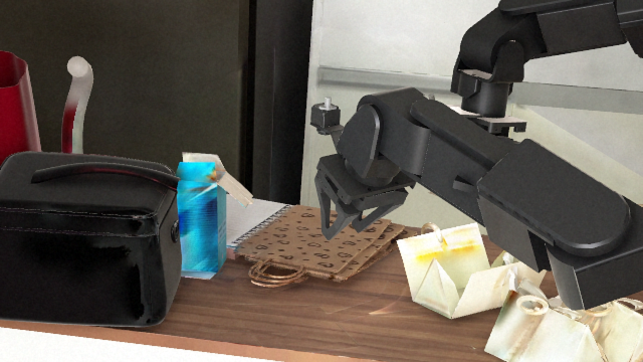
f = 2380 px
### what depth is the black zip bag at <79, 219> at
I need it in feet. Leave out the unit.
8.9

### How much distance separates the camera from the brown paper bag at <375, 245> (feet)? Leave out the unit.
9.9

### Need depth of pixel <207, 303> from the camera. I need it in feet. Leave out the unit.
9.4

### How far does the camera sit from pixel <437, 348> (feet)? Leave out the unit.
9.0

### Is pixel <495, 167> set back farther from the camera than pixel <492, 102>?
No.

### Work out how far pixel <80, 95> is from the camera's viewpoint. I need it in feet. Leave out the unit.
10.3

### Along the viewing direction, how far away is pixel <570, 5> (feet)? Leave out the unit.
9.7

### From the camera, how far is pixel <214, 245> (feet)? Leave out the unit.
9.7

